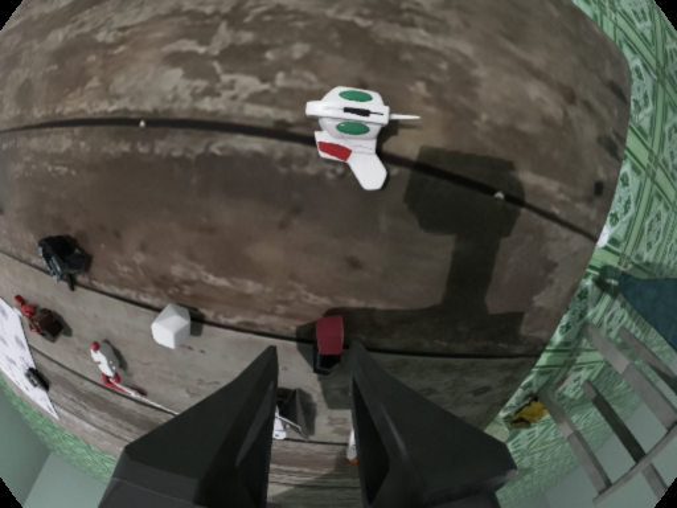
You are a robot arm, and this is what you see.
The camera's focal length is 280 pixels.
(1) Compute the depth of point <306, 126> in camera coordinates.
a: 9.3 cm
b: 4.9 cm
Solution: a
(2) ok so point <136, 281> and the grey chair at <579, 450>, which one is further away from the camera in this shot
a: point <136, 281>
b: the grey chair at <579, 450>
Solution: b
(3) Could you estimate how far point <296, 209> is from the camera?
a: 20.3 cm
b: 39.5 cm
c: 10.4 cm
Solution: c
